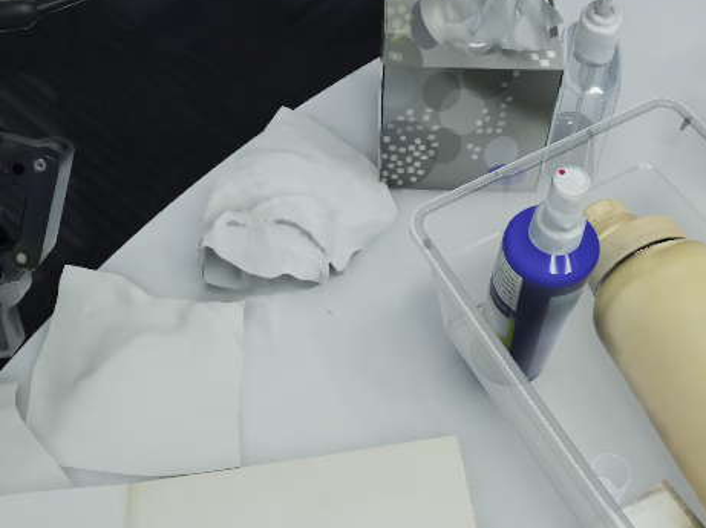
Edge to edge, how wide is the crumpled white tissue at column 334, row 211?
A. 0.137 m B. 0.090 m
Answer: A. 0.137 m
What's the length of the vector from the crumpled white tissue at column 334, row 211 to the tissue at column 111, row 418?
A. 0.343 m B. 0.617 m C. 1.110 m D. 0.191 m
Answer: D. 0.191 m
From this vantage point, how far off is the tissue at column 111, row 418?
A. 1.149 m B. 0.626 m
Answer: B. 0.626 m
